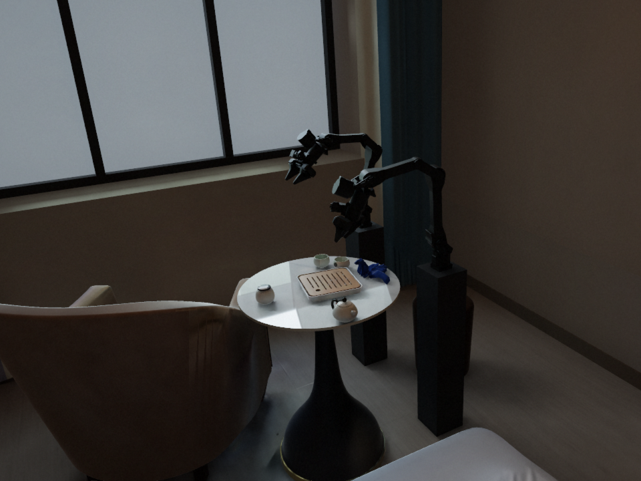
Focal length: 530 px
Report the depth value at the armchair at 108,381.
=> About 5.7 feet.
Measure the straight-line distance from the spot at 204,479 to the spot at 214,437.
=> About 0.7 feet.
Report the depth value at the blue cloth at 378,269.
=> About 6.7 feet.
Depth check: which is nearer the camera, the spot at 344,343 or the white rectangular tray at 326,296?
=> The white rectangular tray at 326,296.
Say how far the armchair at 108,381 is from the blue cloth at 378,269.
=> About 3.3 feet.
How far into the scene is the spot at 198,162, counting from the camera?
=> About 10.9 feet.
